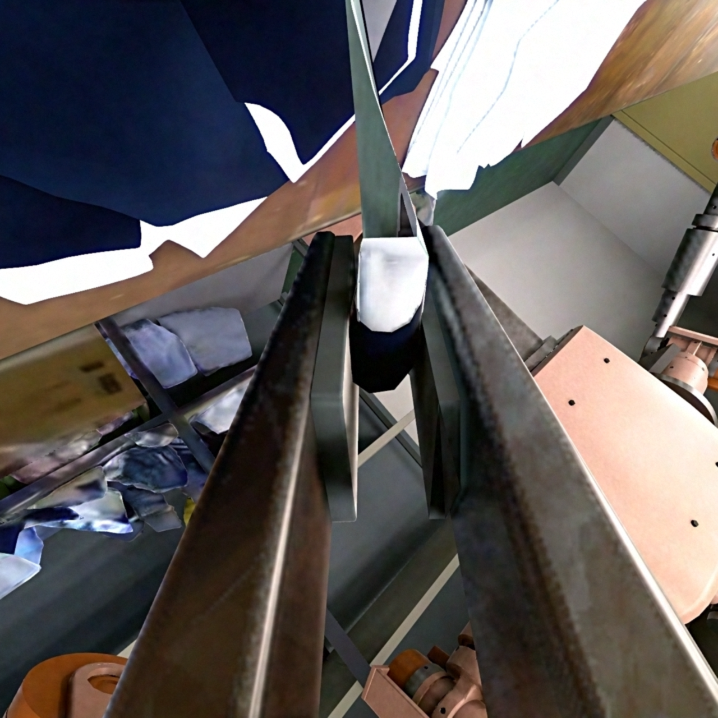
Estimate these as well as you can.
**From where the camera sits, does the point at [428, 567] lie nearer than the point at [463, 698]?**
Nope.

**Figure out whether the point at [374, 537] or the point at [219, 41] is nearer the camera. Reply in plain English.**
The nearer one is the point at [219, 41].

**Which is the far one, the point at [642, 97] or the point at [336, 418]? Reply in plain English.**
The point at [642, 97] is further.

